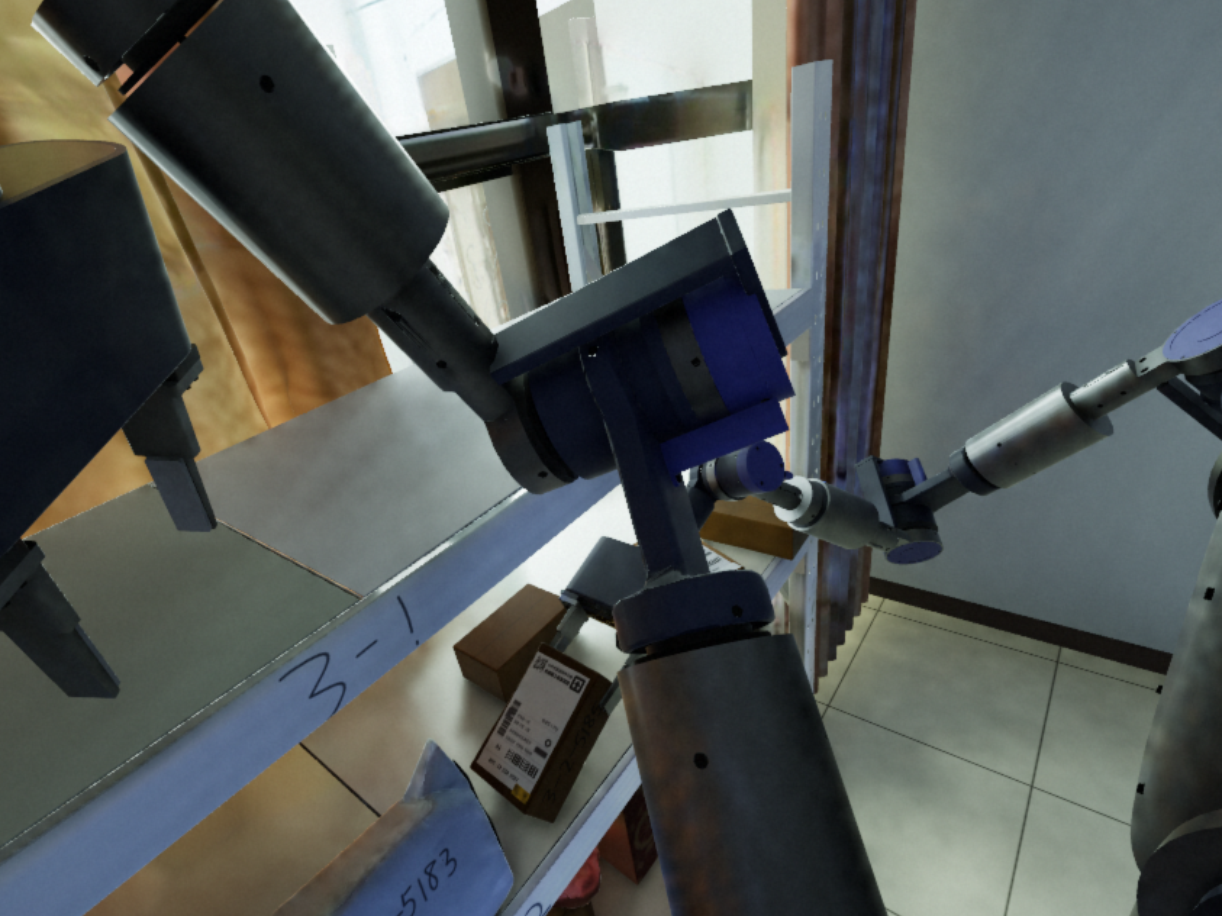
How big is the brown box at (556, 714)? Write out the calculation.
Actual size: about 14.7 cm
Edges: (507, 801), (584, 665)
Size in pixels = sqrt((584 - 507)^2 + (801 - 665)^2) = 156 px
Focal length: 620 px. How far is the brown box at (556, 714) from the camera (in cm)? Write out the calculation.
Depth = focal length * actual size / size in pixels = 620 * 14.7 / 156 = 58.4 cm
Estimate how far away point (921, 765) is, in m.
2.026
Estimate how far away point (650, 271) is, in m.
0.270
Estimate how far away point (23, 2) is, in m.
0.486
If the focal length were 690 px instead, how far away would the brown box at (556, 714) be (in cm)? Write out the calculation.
Depth = focal length * actual size / size in pixels = 690 * 14.7 / 156 = 65.0 cm
